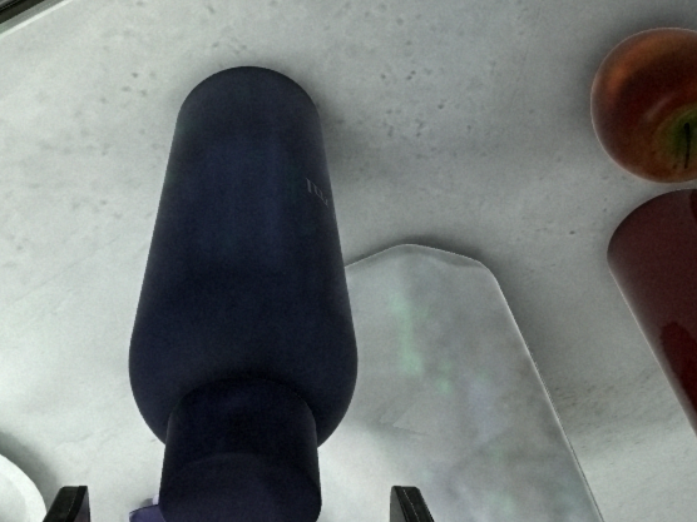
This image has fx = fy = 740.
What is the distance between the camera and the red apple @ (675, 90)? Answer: 0.320 metres
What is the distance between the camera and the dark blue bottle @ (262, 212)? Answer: 0.241 metres
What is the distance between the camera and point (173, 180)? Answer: 0.279 metres
